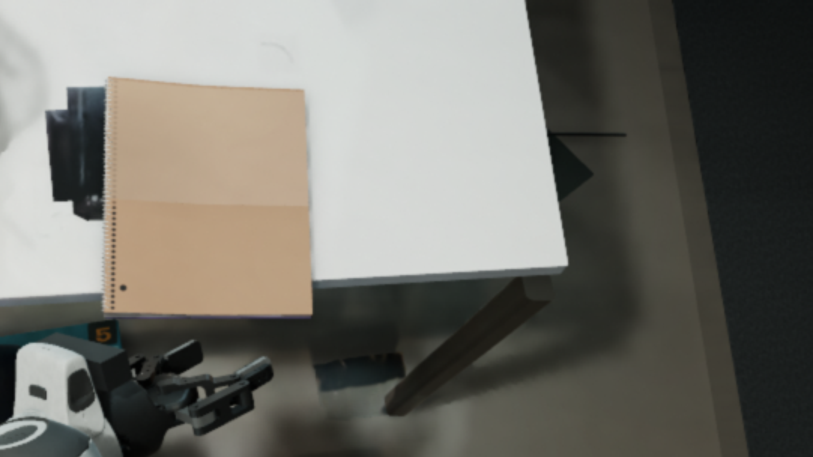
Would a ruler show the spiral notebook as wider than 44 centimetres?

No.

